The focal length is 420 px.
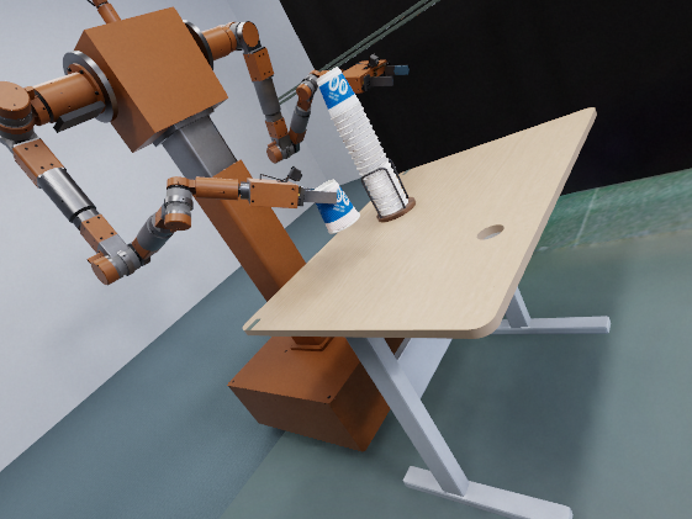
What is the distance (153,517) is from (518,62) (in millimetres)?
2314

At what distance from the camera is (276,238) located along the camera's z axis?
51.78 inches

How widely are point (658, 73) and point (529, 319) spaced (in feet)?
3.527

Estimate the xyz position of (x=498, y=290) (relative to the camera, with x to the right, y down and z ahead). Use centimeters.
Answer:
(20.9, 4.6, 57.2)

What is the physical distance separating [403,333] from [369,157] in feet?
1.740

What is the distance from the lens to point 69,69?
40.48 inches

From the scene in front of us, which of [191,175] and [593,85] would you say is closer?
[191,175]

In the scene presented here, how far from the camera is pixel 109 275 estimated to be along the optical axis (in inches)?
36.84

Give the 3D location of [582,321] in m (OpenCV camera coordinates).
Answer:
(0.701, 0.191, 1.236)

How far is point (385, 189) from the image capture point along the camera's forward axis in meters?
1.034

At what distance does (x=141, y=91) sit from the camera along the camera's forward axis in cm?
106.3

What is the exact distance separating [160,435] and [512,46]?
2.372 meters

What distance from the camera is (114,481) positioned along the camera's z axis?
182.3cm

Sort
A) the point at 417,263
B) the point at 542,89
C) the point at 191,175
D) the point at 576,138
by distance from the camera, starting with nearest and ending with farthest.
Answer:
the point at 417,263 < the point at 576,138 < the point at 191,175 < the point at 542,89

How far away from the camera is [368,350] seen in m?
0.802

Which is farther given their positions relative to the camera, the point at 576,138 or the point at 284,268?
the point at 284,268

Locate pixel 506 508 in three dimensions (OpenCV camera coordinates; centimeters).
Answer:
(34.5, 54.3, 87.5)

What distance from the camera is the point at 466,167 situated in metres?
1.119

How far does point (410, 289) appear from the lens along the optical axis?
27.54 inches

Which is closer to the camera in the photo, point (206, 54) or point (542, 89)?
point (206, 54)

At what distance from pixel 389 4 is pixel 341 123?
50.93 inches

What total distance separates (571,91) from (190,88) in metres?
1.511

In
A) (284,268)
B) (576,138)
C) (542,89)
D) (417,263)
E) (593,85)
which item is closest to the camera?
(417,263)
